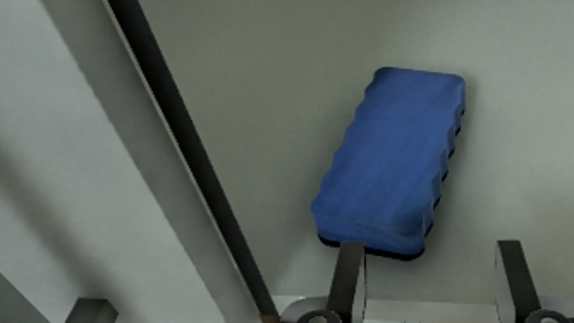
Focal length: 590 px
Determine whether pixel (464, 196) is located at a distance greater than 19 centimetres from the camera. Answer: yes
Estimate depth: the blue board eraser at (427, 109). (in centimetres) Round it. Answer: 30 centimetres
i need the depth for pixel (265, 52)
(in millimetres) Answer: 396 millimetres
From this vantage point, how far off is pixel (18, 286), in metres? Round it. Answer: 0.26 metres
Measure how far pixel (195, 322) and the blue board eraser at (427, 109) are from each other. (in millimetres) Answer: 144 millimetres
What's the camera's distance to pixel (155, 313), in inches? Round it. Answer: 10 inches
